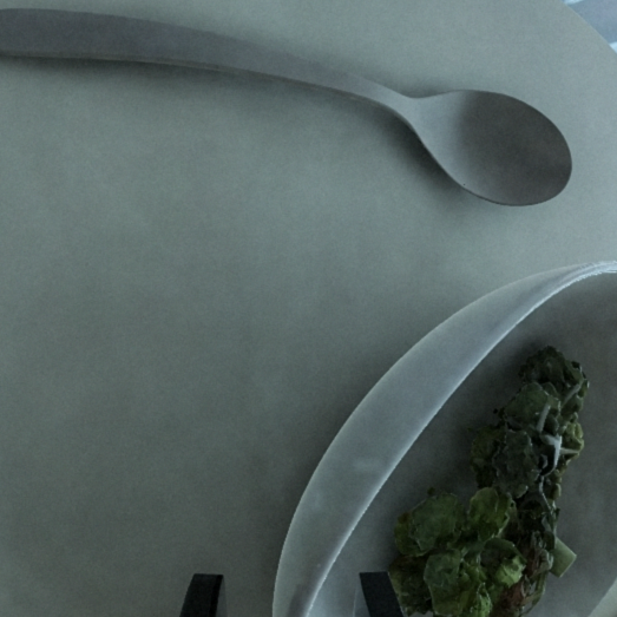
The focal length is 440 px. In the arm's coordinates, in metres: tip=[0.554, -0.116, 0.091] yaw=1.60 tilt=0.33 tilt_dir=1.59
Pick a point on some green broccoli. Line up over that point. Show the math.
Green broccoli: at (467, 599)
Spot straight below the gripper: (278, 577)
Error right in the picture ~ 0.057 m
Error up in the picture ~ -0.022 m
Picture right, in the arm's axes = (cos(yaw), sin(yaw)) = (cos(1.60), sin(1.60)) = (-0.029, 1.000)
Picture up, in the arm's axes = (-sin(yaw), cos(yaw)) = (-1.000, -0.029)
Move = error right * picture right + error up * picture up = 0.057 * (-0.029, 1.000) + (-0.022) * (-1.000, -0.029) = (0.020, 0.058) m
Target = tip + move = (0.554, -0.116) + (0.020, 0.058) = (0.574, -0.058) m
Distance to move = sqrt(0.020**2 + 0.058**2) = 0.061 m
Already lined up (within 0.02 m)? 0.061 >= 0.02, so no
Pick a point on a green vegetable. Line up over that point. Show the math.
Green vegetable: at (525, 447)
Spot straight below the gripper: (278, 577)
Error right in the picture ~ 0.064 m
Error up in the picture ~ 0.033 m
Picture right, in the arm's axes = (cos(yaw), sin(yaw)) = (cos(1.60), sin(1.60)) = (-0.029, 1.000)
Picture up, in the arm's axes = (-sin(yaw), cos(yaw)) = (-1.000, -0.029)
Move = error right * picture right + error up * picture up = 0.064 * (-0.029, 1.000) + 0.033 * (-1.000, -0.029) = (-0.035, 0.063) m
Target = tip + move = (0.554, -0.116) + (-0.035, 0.063) = (0.519, -0.053) m
Distance to move = sqrt((-0.035)**2 + 0.063**2) = 0.072 m
Already lined up (within 0.02 m)? 0.072 >= 0.02, so no
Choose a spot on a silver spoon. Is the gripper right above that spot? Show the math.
Silver spoon: at (484, 129)
Spot straight below the gripper: (278, 577)
Error right in the picture ~ 0.083 m
Error up in the picture ~ 0.127 m
Picture right, in the arm's axes = (cos(yaw), sin(yaw)) = (cos(1.60), sin(1.60)) = (-0.029, 1.000)
Picture up, in the arm's axes = (-sin(yaw), cos(yaw)) = (-1.000, -0.029)
Move = error right * picture right + error up * picture up = 0.083 * (-0.029, 1.000) + 0.127 * (-1.000, -0.029) = (-0.129, 0.079) m
Target = tip + move = (0.554, -0.116) + (-0.129, 0.079) = (0.425, -0.037) m
Distance to move = sqrt((-0.129)**2 + 0.079**2) = 0.151 m
Lined up (within 0.02 m)? 0.151 >= 0.02, so no
